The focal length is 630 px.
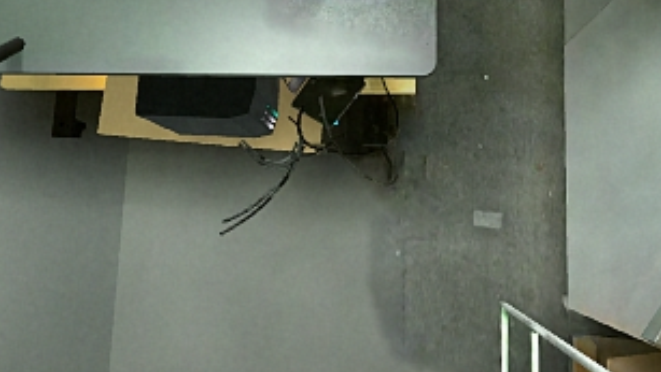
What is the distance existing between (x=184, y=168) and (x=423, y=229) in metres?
0.659

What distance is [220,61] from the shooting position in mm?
894

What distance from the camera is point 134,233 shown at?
178.5 centimetres

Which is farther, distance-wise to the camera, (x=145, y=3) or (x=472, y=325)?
(x=472, y=325)

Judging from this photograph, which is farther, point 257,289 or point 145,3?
point 257,289

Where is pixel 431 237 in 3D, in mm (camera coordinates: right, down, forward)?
(233, 117, 1738)

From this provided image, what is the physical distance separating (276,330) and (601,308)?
75.6cm

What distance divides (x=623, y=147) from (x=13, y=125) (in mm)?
1598

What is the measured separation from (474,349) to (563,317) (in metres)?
0.216

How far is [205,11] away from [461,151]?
39.25 inches

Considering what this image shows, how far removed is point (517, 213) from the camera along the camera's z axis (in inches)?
68.09

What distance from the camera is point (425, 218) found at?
1742 mm

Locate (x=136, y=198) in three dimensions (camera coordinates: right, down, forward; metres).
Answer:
(-0.568, 0.039, 1.790)

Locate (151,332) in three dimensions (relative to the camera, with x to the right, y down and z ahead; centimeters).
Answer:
(-50.5, 39.9, 176.8)

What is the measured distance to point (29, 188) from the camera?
1813mm

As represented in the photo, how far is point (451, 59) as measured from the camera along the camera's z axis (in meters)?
1.758

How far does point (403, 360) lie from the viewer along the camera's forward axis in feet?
5.669

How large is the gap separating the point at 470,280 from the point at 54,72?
1.176m

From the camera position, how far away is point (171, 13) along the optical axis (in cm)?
90.2

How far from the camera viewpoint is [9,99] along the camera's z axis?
72.16 inches
